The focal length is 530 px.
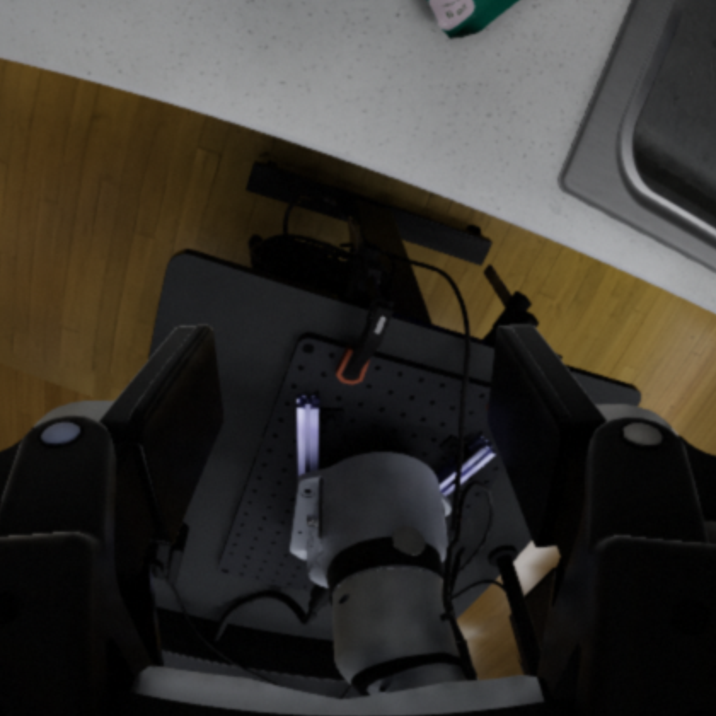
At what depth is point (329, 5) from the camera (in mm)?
307

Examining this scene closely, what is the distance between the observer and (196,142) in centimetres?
114.3

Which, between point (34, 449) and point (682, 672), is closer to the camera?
point (682, 672)

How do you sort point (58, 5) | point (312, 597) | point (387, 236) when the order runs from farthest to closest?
point (387, 236)
point (312, 597)
point (58, 5)

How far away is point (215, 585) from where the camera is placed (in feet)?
2.634

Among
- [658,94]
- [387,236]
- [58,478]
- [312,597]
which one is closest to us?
[58,478]

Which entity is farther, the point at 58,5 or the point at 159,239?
the point at 159,239

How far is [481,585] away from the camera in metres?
0.841

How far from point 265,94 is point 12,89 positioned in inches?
45.57

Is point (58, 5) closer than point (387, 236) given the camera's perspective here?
Yes

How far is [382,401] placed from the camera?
581 millimetres

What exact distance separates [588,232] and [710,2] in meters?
0.342

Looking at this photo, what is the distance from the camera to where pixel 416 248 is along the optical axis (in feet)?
4.365

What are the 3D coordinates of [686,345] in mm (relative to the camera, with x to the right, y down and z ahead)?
(1127, -11, 1579)

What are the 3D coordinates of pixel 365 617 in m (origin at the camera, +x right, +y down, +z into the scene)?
(0.006, 0.224, 0.418)

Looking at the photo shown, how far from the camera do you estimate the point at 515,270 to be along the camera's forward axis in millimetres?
1382

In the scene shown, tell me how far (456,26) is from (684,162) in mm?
374

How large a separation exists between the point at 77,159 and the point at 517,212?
3.868 feet

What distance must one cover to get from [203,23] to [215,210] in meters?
0.976

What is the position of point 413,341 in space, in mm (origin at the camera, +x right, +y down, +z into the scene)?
(58, -17, 555)

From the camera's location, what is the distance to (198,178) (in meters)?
1.193

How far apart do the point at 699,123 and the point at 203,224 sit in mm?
1115

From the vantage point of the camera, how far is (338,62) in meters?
0.330
